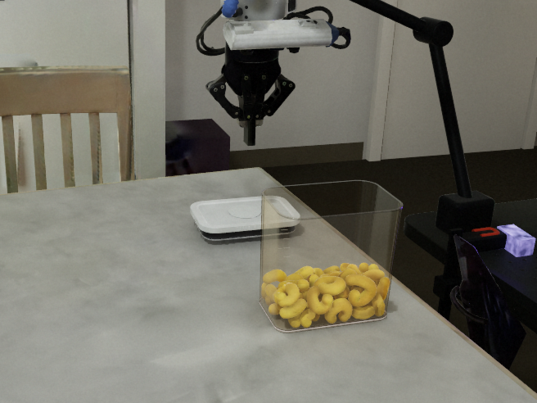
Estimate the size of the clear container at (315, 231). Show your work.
True span ≈ 17.9 cm
Edge pixels: (331, 182), (331, 327)
Span in pixels = 327 - 182 = 145 px
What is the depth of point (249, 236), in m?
1.056
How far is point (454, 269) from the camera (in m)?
1.049
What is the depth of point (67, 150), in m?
1.577
